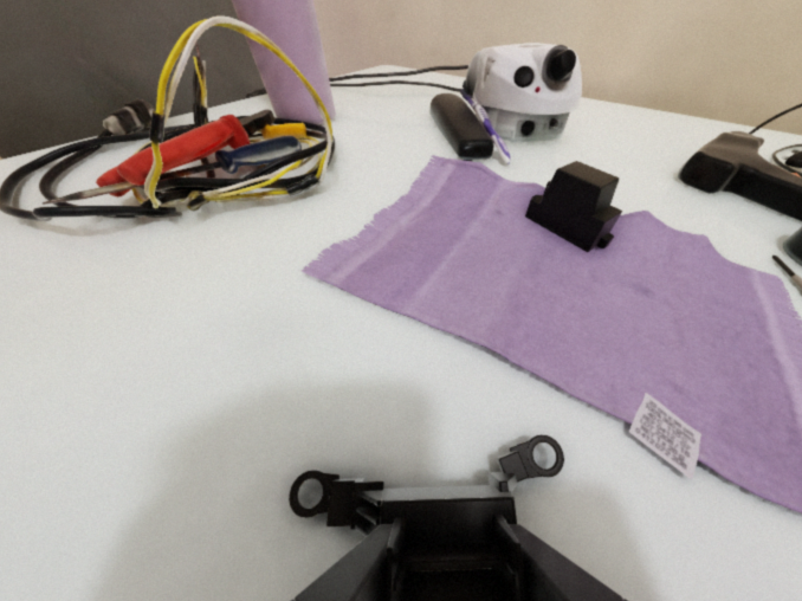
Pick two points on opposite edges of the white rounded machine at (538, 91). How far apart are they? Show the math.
True span ≈ 13.7 cm
Opposite edges: (472, 97), (581, 88)
Apparent span = √((581 − 472)² + (97 − 88)²) = 109 px
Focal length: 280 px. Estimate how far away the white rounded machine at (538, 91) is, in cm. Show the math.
Distance = focal length × true span / apparent span = 280 × 13.7 / 109 = 35.2 cm
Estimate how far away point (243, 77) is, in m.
0.544
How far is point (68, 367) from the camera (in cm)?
14.8
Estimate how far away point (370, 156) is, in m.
0.331
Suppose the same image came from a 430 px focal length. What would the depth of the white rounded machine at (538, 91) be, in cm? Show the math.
Distance = focal length × true span / apparent span = 430 × 13.7 / 109 = 54.0 cm
